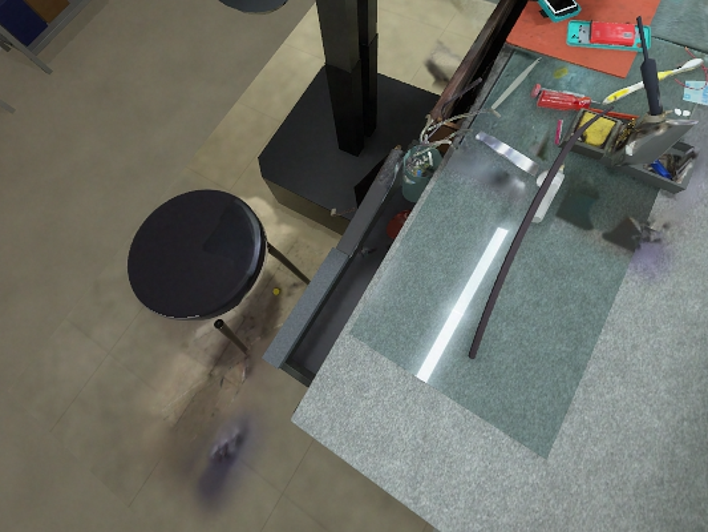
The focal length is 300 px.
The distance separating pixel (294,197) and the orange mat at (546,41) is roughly 82.3 centimetres.
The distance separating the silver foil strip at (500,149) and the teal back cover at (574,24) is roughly 28.8 centimetres.
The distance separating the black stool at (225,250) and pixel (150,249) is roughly 20.9 centimetres.
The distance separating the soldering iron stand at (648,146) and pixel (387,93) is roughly 93.7 centimetres.
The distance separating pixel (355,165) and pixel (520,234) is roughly 82.3 centimetres.
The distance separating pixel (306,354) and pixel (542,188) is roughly 46.6 centimetres.
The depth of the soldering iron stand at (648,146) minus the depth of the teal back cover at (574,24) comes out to -11.4 centimetres.
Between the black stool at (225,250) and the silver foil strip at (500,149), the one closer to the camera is the silver foil strip.
